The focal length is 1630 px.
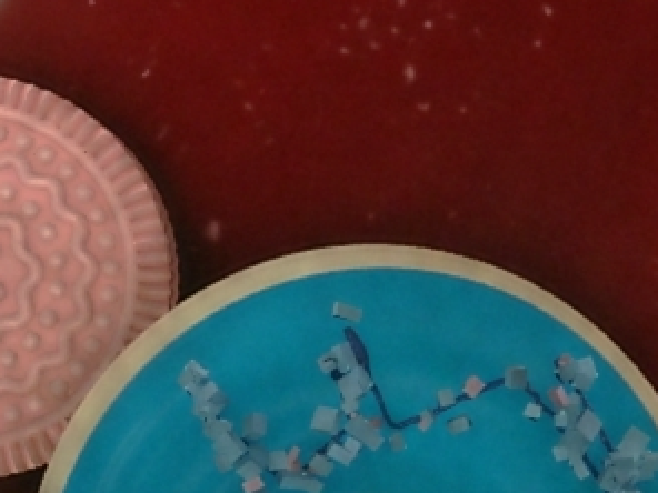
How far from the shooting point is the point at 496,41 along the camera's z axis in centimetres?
18.4

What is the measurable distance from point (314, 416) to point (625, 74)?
6.0 centimetres

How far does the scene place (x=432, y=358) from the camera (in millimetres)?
149

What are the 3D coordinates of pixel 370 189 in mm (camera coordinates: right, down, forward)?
(5, -6, 184)

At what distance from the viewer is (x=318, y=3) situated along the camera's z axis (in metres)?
0.185

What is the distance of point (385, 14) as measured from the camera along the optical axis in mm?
185

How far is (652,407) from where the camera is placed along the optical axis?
0.509 feet

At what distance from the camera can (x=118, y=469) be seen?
15.0cm

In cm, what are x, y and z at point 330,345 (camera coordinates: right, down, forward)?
(0.0, 0.9, 15.0)

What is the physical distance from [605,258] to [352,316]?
44 millimetres

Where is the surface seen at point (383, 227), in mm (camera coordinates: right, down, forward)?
(6, -2, 184)

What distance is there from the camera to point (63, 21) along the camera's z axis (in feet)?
0.612

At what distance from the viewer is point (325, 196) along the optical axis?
0.184m

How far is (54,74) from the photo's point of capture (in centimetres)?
18.6

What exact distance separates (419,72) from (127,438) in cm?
5.8
